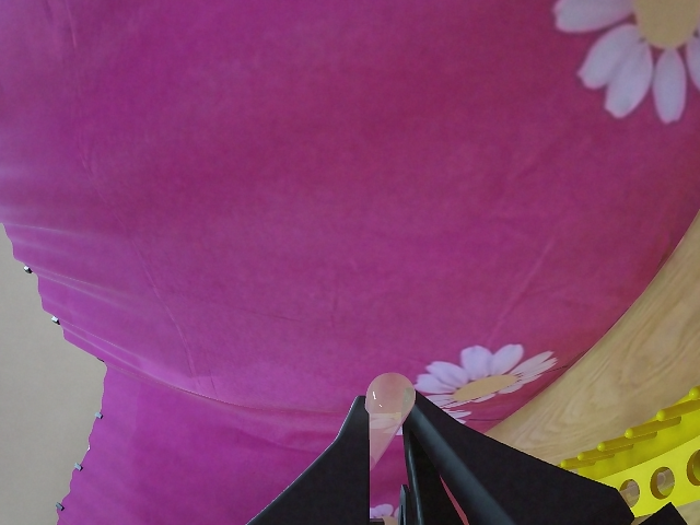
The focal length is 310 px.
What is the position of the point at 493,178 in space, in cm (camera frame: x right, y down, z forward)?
(9.1, -5.3, 17.4)

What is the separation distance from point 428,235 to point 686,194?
0.263 metres

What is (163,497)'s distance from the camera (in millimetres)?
506

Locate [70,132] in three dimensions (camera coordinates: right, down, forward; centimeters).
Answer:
(-24.0, -11.1, 16.7)

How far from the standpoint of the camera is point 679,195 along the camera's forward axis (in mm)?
155

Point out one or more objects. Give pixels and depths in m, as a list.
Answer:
- clear test tube (391, 413): 0.071 m

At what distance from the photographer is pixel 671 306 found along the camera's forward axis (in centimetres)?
16.8

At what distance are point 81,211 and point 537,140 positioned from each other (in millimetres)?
419

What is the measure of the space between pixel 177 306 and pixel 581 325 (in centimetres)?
45.5

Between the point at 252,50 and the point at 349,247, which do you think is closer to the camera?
the point at 252,50

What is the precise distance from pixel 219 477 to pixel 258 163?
0.731 m

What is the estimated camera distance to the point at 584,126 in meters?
0.132

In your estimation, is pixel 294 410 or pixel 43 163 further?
pixel 294 410

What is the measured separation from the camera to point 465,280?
0.746 feet

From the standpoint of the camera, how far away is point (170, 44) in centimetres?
12.6

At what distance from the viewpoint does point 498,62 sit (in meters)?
0.118

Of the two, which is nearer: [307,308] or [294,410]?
[307,308]

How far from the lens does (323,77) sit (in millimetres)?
135
